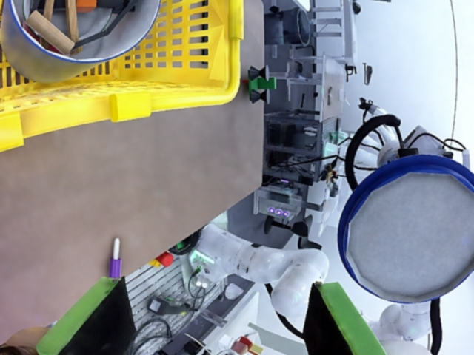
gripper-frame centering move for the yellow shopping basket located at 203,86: 3 centimetres left, 12 centimetres up
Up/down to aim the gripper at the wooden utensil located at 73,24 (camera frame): up
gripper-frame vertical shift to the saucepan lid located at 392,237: 3 centimetres down
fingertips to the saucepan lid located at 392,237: 19 centimetres
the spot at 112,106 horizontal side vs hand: left
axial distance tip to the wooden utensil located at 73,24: 11 centimetres
